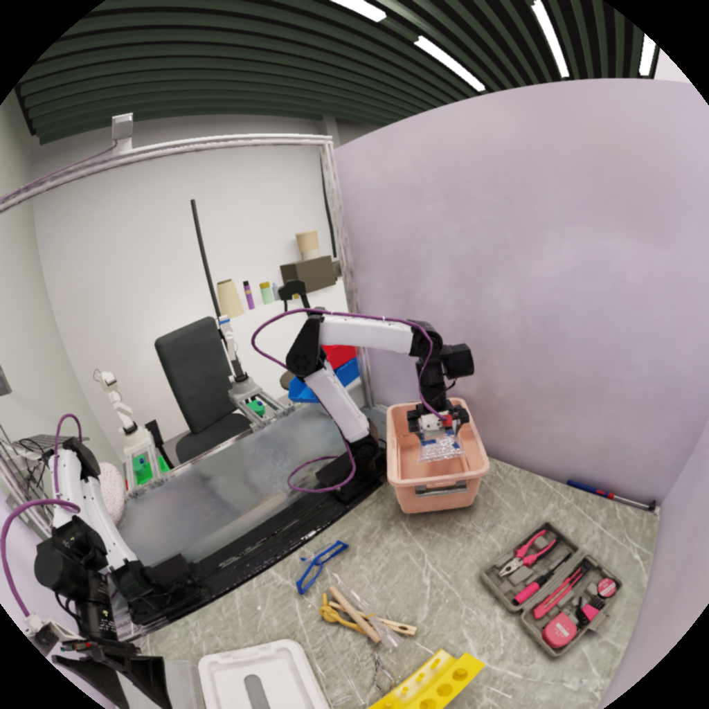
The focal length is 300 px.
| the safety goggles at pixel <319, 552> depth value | 51.4 cm |
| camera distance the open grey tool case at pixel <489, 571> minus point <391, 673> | 14.3 cm |
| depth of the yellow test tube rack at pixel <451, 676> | 21.8 cm |
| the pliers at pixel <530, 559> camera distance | 41.3 cm |
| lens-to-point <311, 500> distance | 70.2 cm |
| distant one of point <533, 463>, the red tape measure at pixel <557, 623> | Point <533, 463> |
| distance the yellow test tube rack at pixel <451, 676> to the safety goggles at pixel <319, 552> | 36.1 cm |
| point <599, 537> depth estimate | 40.2 cm |
